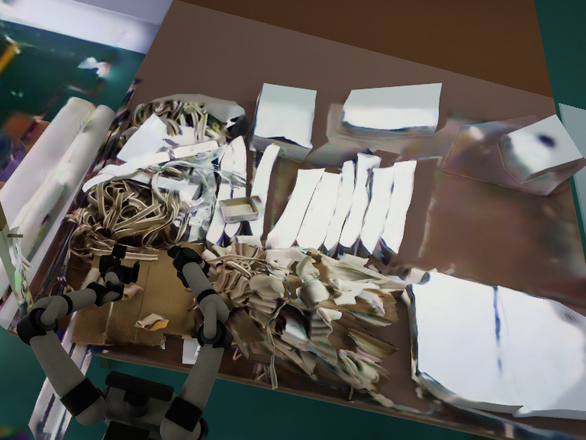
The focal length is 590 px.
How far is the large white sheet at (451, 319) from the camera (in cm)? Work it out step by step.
True span ≈ 53.9 cm
Edges: (441, 273), (471, 407)
Span in the image = √((471 − 441)² + (407 − 273)²) = 137 px
Depth = focal length × true span ÷ span in the image = 590 × 53.9 ÷ 137 = 232.1 cm
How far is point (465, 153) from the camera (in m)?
2.99
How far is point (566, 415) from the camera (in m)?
2.22
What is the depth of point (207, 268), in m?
2.00
